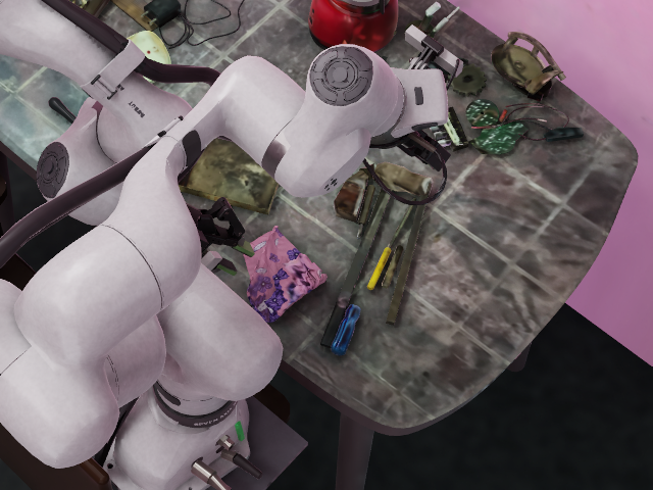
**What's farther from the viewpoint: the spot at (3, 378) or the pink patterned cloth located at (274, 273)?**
The pink patterned cloth located at (274, 273)

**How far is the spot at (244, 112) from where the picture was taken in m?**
1.64m

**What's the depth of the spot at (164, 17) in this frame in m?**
2.45m

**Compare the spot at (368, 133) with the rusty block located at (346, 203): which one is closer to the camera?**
The spot at (368, 133)

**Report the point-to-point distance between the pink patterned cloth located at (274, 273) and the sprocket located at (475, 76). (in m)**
0.50m

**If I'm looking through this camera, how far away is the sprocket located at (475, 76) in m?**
2.44m

